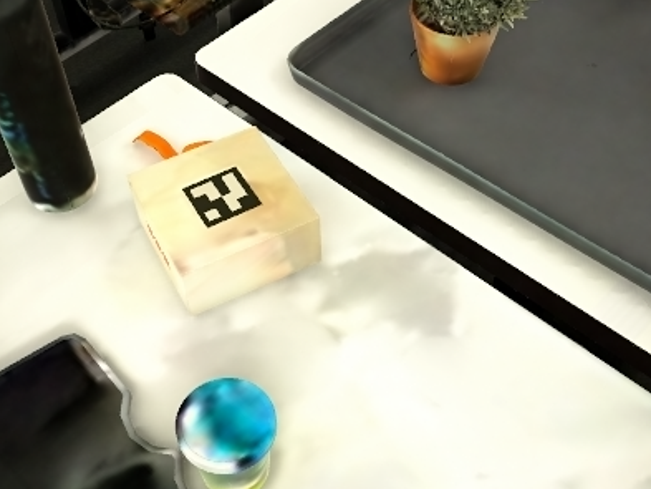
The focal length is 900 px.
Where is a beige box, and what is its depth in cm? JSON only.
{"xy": [231, 246], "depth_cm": 76.0}
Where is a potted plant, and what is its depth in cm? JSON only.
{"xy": [439, 20], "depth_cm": 86.3}
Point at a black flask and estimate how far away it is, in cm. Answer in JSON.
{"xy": [47, 143], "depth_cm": 80.5}
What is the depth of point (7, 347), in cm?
78.6
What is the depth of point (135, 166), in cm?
91.2
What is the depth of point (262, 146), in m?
0.83
